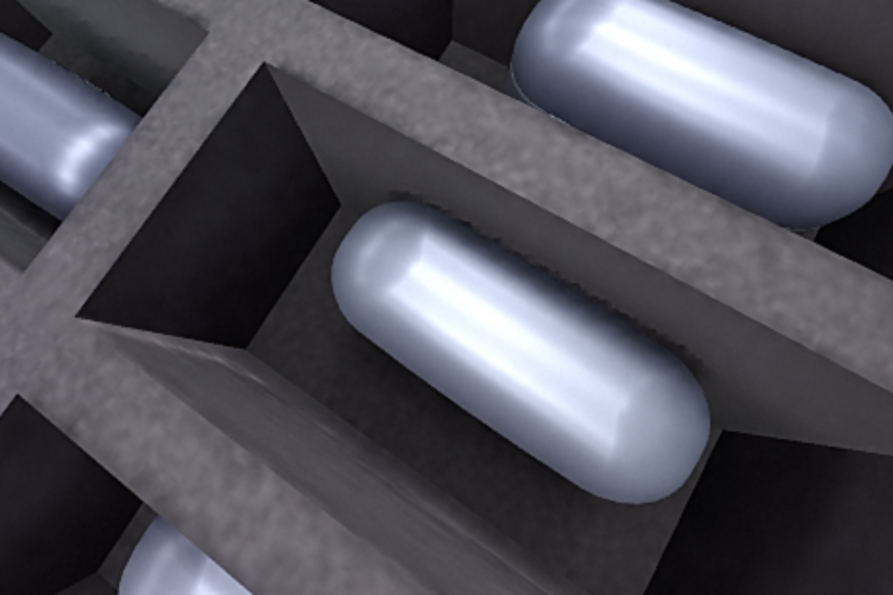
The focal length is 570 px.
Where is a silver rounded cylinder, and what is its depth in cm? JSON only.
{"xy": [530, 353], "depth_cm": 7.4}
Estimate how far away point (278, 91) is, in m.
0.081
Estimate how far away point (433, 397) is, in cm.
11.8
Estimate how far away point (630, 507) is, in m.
0.108
